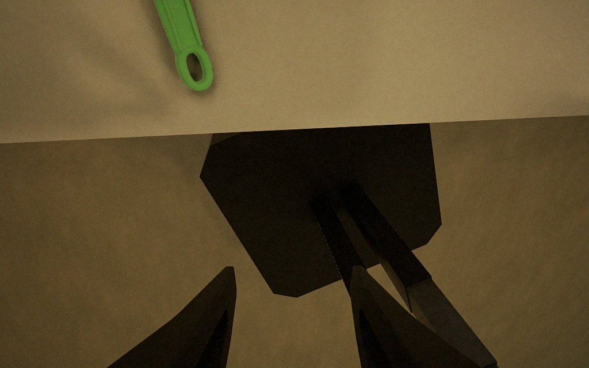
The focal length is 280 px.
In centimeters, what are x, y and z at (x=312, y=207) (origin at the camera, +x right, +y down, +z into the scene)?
(4.9, 6.4, 77.5)

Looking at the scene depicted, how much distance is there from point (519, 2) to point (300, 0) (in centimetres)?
13.6

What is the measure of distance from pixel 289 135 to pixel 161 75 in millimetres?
542

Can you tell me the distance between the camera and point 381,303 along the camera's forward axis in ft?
0.25

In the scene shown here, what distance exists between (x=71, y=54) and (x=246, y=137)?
1.743 feet

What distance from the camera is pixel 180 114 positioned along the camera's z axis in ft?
0.55

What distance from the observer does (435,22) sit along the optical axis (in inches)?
6.63

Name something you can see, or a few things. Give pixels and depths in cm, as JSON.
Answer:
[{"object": "green bottle brush", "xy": [182, 17], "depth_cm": 13.4}]

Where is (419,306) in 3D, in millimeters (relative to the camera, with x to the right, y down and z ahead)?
(202, 199, 454)

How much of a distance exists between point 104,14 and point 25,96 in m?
0.06

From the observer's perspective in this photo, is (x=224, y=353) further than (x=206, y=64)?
No

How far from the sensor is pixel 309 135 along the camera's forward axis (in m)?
0.70

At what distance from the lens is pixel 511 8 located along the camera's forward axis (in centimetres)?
17.2

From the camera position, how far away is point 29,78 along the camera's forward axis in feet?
0.48

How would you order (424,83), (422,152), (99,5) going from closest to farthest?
(99,5), (424,83), (422,152)

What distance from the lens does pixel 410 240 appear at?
36.69 inches

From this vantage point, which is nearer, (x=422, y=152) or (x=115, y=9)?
(x=115, y=9)

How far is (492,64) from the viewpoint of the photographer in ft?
0.61
